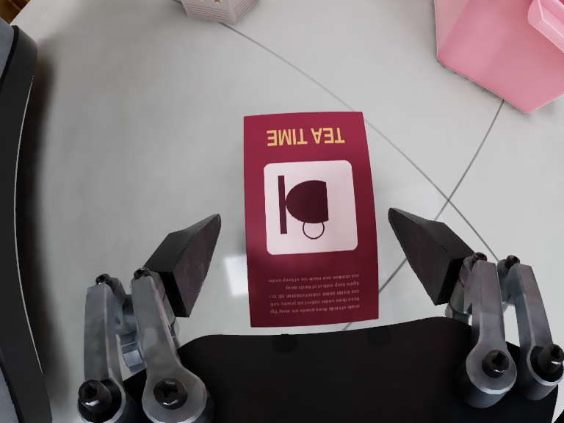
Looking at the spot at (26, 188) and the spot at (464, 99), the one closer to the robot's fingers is the spot at (464, 99).
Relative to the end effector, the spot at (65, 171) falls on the left.
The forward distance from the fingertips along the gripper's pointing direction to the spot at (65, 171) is 81 mm.
